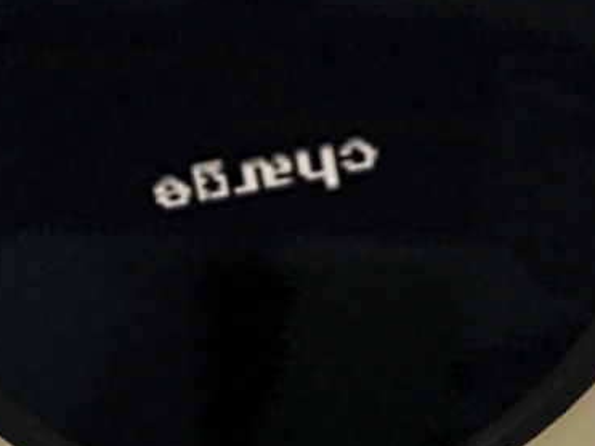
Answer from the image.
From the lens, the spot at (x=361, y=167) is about 0.08 metres away.
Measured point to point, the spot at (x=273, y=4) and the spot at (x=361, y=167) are 0.02 metres apart.
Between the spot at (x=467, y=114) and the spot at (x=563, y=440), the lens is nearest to the spot at (x=467, y=114).
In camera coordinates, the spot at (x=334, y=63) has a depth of 0.08 metres.
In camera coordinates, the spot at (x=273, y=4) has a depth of 0.08 metres.
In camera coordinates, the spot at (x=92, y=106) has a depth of 0.08 metres.
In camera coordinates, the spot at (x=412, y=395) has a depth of 0.09 metres.
